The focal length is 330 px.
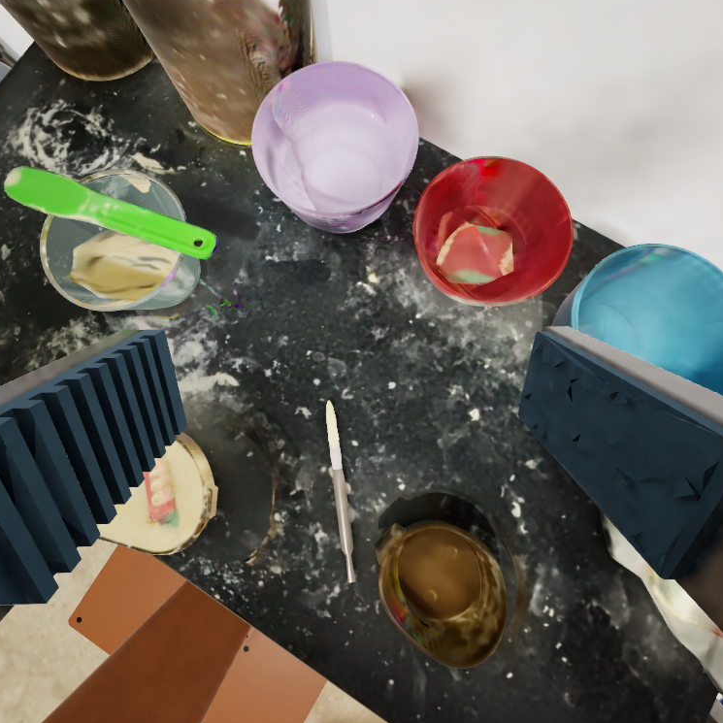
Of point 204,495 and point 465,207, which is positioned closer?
point 204,495

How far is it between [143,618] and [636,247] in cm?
106.7

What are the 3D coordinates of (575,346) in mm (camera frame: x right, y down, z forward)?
(41, -3, 63)

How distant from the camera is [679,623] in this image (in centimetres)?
22.8

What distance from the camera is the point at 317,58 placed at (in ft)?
0.878

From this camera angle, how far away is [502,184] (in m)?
0.255

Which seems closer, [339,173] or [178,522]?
[178,522]

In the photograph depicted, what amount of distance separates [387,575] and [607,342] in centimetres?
24.4

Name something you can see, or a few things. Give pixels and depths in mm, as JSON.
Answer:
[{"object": "round brown container", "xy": [452, 592], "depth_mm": 236}, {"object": "pinkish-red chunk", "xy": [488, 261], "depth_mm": 238}, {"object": "green plastic spatula", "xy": [22, 182], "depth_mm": 219}]

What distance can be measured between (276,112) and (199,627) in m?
0.661

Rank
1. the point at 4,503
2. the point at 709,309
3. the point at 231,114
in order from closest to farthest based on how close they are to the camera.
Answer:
1. the point at 4,503
2. the point at 709,309
3. the point at 231,114

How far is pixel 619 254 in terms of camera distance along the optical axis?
0.677ft

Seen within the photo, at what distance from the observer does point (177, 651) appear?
0.444 metres

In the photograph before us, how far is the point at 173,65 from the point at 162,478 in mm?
284

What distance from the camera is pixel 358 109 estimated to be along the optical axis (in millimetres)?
247

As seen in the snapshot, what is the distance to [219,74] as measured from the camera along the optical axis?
0.731 ft

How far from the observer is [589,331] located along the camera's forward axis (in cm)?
25.8

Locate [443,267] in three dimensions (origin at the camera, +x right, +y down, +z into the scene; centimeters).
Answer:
(6.1, -7.0, 24.0)
